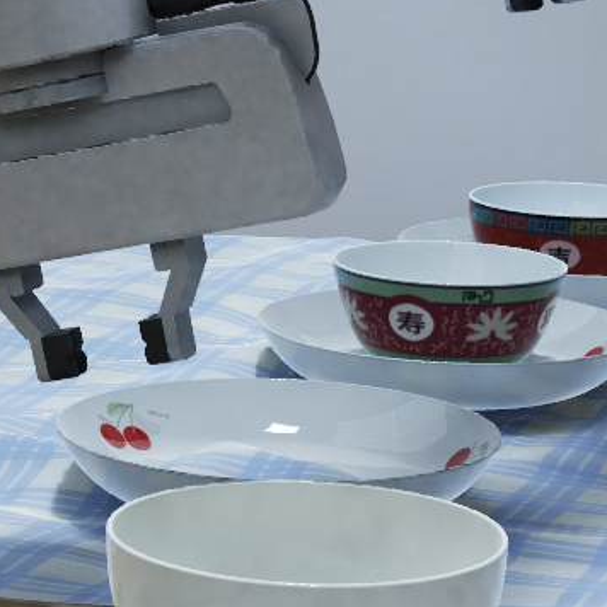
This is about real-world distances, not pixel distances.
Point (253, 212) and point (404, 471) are 0.27 metres apart.
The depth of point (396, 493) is 1.21 metres.
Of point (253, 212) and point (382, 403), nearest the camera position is point (253, 212).
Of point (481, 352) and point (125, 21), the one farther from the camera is point (481, 352).
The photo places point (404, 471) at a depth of 1.47 metres.
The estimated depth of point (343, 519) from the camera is 1.22 metres.
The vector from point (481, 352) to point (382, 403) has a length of 0.13 metres.
